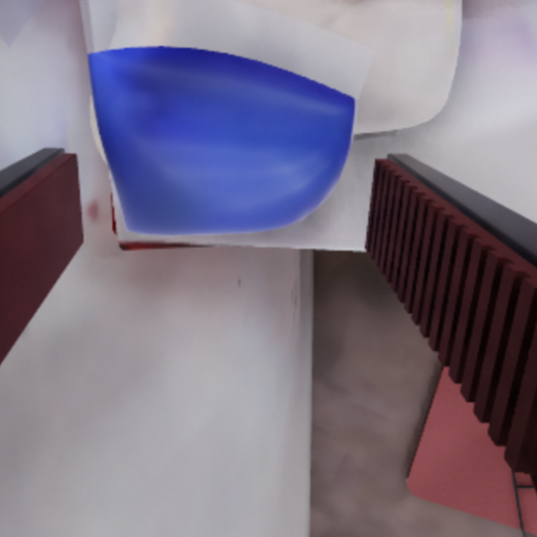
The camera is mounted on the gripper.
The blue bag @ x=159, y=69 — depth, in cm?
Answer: That's 10.3 centimeters.
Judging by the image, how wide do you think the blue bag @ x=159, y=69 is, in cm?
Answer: I'd put it at 5.3 centimeters.
